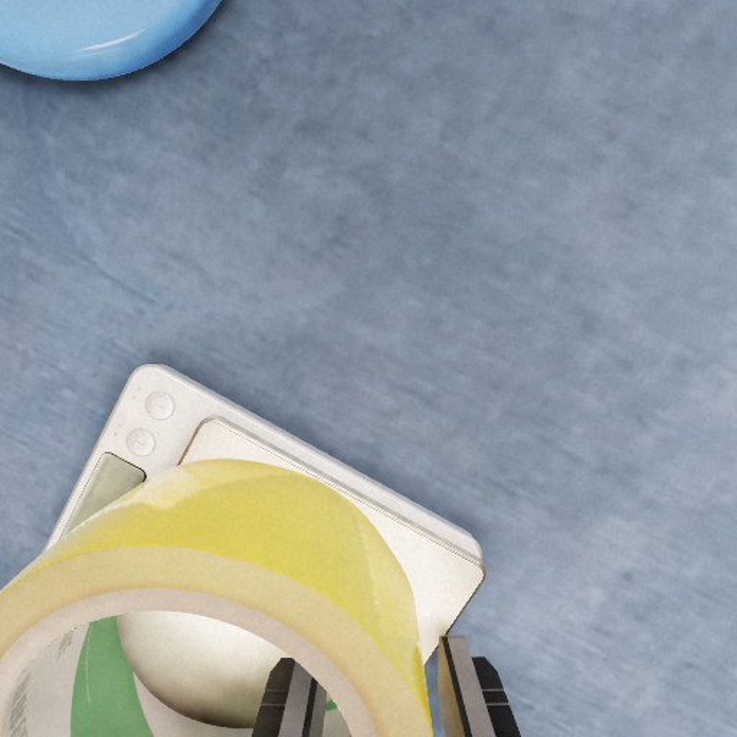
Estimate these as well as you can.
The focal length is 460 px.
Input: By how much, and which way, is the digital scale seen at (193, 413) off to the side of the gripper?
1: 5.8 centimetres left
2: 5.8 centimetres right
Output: 1
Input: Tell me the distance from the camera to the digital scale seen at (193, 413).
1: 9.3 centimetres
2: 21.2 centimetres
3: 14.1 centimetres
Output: 3
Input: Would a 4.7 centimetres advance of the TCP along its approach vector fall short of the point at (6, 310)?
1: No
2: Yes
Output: 1
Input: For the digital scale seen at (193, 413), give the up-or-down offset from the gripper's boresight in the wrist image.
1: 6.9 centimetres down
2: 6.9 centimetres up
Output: 2
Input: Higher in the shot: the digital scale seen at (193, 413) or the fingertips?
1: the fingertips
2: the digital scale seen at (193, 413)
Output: 2
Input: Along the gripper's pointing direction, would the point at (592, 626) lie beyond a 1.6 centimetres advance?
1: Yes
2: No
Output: 1
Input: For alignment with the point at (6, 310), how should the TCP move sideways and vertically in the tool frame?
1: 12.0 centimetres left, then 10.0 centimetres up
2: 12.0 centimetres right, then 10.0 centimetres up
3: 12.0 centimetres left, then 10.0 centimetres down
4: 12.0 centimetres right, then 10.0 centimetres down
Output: 1
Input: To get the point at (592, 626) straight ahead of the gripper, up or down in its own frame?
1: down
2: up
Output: 1
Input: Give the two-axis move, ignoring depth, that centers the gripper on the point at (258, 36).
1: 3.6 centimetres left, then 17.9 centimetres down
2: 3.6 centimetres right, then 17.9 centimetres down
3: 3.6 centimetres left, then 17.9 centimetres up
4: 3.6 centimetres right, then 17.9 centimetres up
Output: 3
